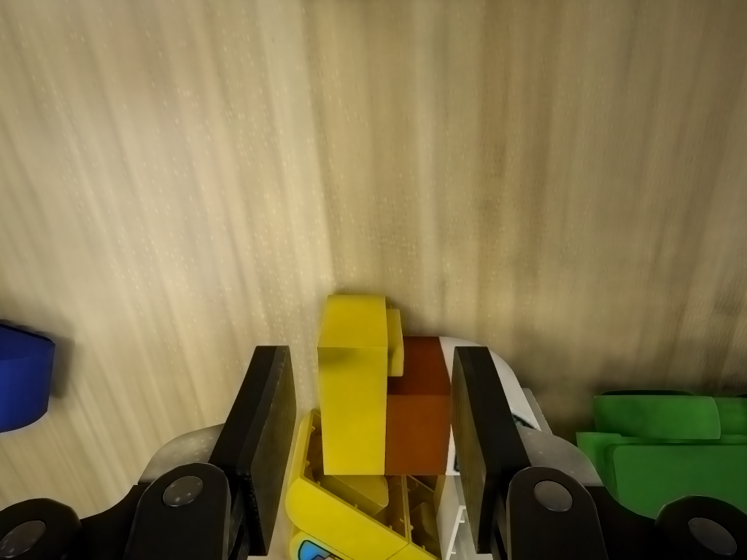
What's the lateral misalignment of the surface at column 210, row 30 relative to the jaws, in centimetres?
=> 4.2 cm left
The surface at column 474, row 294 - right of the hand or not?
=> Yep
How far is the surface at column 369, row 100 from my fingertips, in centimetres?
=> 7.5 cm
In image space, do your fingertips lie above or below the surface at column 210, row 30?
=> Below
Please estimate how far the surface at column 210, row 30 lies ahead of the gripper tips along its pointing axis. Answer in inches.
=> 1.7 in
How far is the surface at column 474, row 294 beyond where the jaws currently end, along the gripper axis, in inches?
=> 1.7 in
